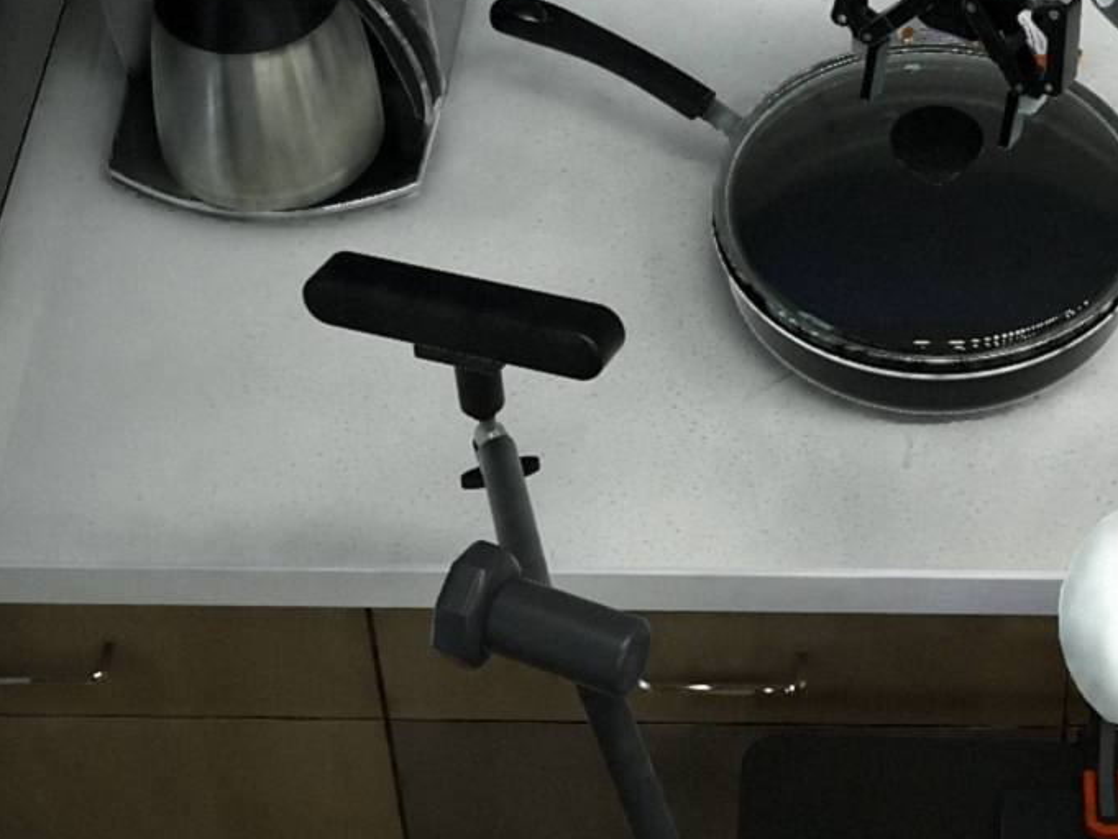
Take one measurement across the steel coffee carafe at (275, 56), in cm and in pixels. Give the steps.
Real span ≈ 18.2 cm
Opposite edges: (153, 74), (428, 35)
Apparent span = √((428 - 153)² + (74 - 35)²) = 278 px
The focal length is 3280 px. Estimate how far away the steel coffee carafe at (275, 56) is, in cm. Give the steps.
Depth = focal length × real span / apparent span = 3280 × 18.2 / 278 = 214.7 cm
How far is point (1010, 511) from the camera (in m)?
1.965
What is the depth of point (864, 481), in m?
1.982
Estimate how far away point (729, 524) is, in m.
1.960
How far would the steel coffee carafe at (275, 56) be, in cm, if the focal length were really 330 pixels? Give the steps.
Depth = focal length × real span / apparent span = 330 × 18.2 / 278 = 21.6 cm
